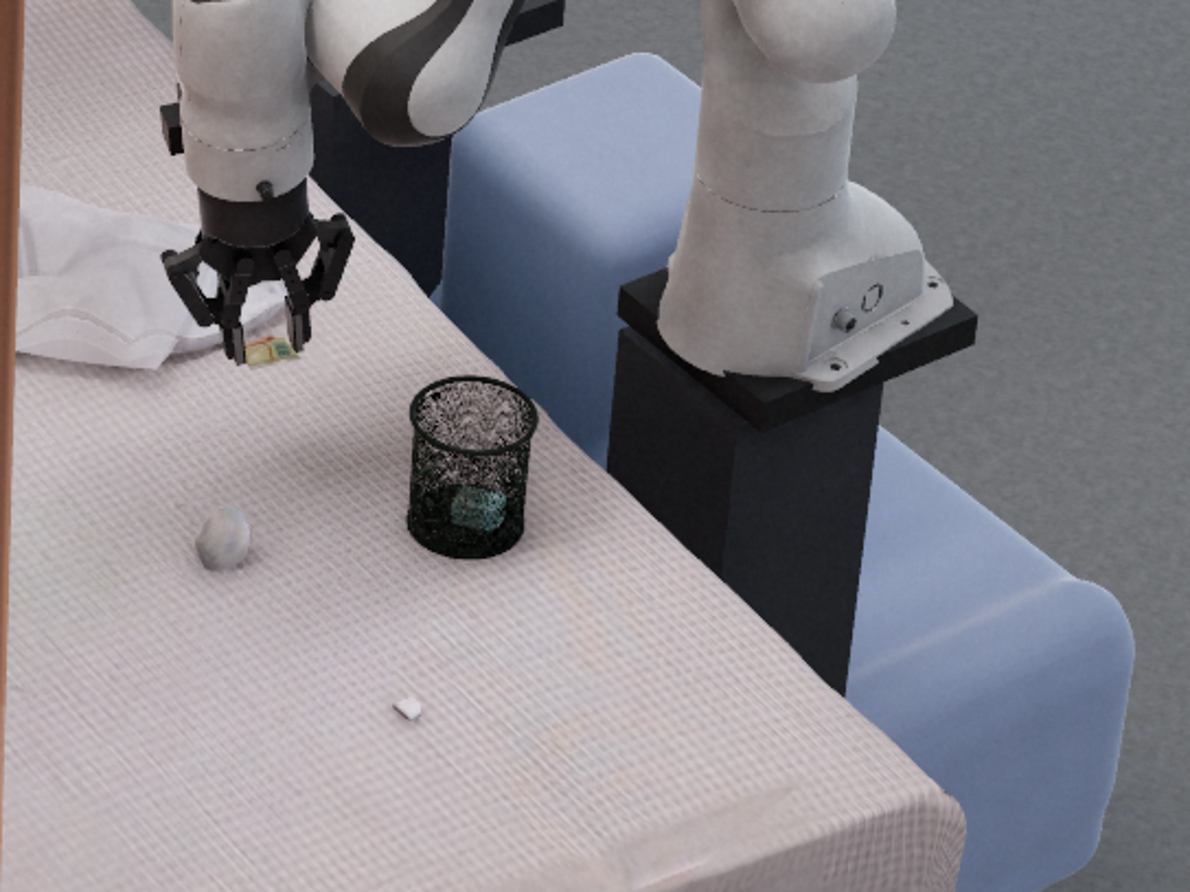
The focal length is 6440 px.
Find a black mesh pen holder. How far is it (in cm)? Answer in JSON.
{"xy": [461, 540], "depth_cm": 450.4}
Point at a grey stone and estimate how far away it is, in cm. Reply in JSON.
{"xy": [231, 540], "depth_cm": 448.3}
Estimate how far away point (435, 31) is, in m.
4.24
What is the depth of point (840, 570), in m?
4.83
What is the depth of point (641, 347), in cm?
473.0
